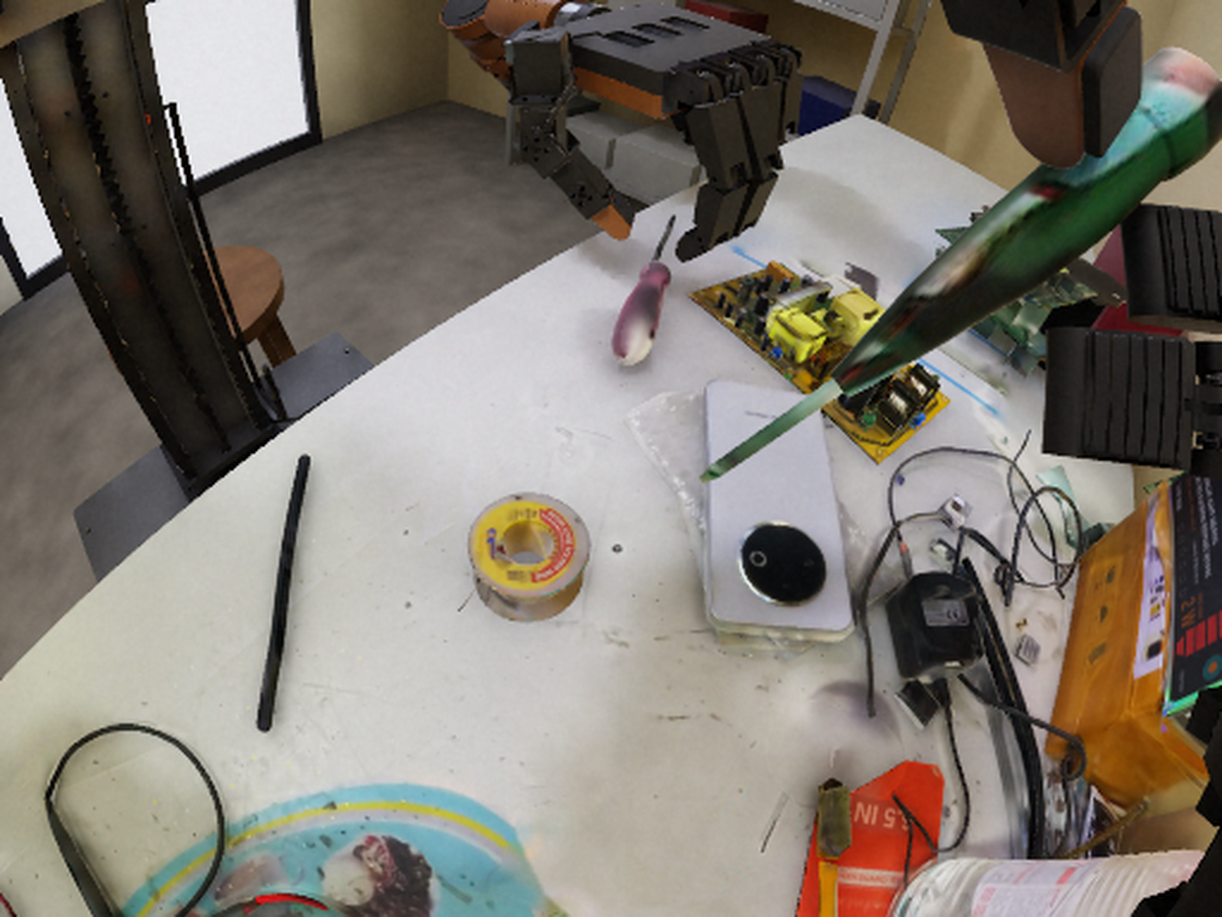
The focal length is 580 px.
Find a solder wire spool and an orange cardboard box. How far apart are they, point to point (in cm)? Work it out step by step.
Solder wire spool: at (552, 528), depth ≈ 27.2 cm
Orange cardboard box: at (1101, 686), depth ≈ 23.0 cm
Difference across the image ≈ 32.0 cm
Depth difference = 27.2 - 23.0 = 4.2 cm
Total distance = √(difference across the image² + depth difference²) = √(32.0² + 4.2²) = 32.3 cm
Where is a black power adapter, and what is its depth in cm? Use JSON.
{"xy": [946, 645], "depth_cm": 25.6}
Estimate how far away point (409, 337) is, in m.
1.49
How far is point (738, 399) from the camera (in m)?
0.37
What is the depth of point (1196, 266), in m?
0.07
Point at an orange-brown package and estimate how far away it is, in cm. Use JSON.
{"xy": [1146, 665], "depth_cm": 19.9}
